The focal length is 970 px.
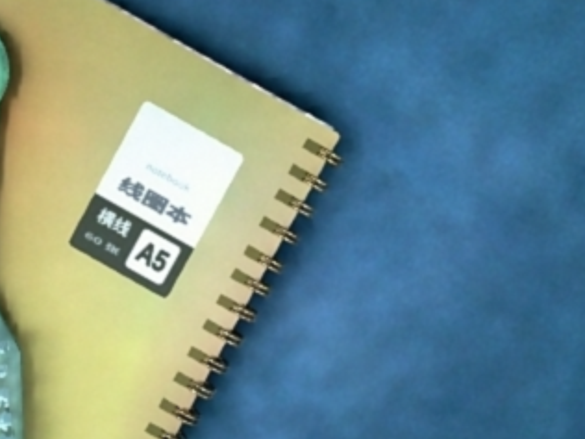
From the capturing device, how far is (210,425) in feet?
1.02

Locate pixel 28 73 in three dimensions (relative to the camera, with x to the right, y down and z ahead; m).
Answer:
(-0.080, -0.044, 0.291)

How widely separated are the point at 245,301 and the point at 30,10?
0.11 m

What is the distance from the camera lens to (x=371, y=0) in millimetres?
307

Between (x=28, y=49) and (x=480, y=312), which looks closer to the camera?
(x=28, y=49)

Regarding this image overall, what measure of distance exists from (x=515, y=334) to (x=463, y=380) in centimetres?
2.2

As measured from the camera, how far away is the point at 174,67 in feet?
0.96

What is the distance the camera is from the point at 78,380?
29.6 cm

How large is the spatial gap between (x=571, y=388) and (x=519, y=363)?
0.061ft

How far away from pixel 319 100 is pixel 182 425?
11.2cm

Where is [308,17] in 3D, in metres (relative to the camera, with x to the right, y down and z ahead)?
(0.005, -0.063, 0.306)

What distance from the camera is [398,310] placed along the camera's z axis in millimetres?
312

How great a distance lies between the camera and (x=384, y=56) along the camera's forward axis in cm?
30.8

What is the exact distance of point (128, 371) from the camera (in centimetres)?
29.7

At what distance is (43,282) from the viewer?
294 millimetres

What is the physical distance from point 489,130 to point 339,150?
0.05 metres

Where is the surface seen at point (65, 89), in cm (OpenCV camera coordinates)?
(-6.9, -3.9, 29.1)

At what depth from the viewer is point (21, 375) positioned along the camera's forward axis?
292 mm
